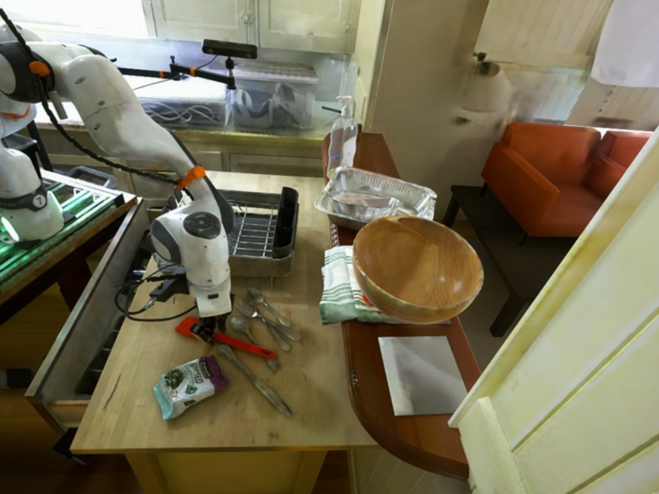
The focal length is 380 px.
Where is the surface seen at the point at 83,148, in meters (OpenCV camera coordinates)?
(-0.444, -0.178, 0.684)

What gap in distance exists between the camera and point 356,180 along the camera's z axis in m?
1.207

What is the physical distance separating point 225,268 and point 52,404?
0.537 m

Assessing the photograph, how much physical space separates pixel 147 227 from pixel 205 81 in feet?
3.012

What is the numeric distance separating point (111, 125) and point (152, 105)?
1.235 meters

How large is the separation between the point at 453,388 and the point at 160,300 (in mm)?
617

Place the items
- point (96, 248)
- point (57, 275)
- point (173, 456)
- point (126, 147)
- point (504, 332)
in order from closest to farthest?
point (126, 147) → point (173, 456) → point (57, 275) → point (96, 248) → point (504, 332)

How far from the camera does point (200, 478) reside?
3.835 ft

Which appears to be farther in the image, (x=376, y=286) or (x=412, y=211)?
(x=412, y=211)

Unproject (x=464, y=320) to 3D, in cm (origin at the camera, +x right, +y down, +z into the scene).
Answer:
(80.6, 43.9, 226.8)

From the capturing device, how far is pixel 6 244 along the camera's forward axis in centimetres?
105.0

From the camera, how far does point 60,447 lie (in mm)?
1430

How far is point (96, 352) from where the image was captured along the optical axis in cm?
103.8

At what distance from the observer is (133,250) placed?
4.384 ft

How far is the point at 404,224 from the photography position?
0.917 metres

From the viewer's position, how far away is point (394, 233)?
92.4cm
